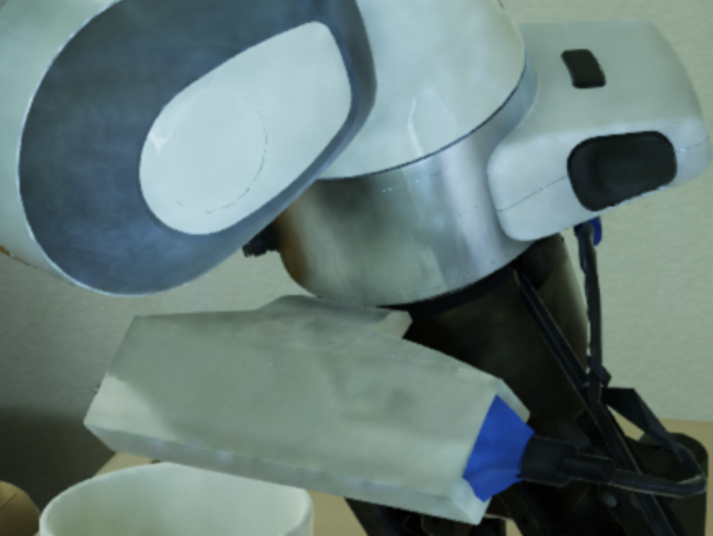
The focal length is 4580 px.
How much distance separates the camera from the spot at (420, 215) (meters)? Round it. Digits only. 1.3
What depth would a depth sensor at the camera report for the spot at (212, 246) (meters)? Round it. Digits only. 1.2
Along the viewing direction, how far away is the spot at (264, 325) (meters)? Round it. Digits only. 1.3
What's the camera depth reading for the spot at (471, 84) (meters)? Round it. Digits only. 1.3
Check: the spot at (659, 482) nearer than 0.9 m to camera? no
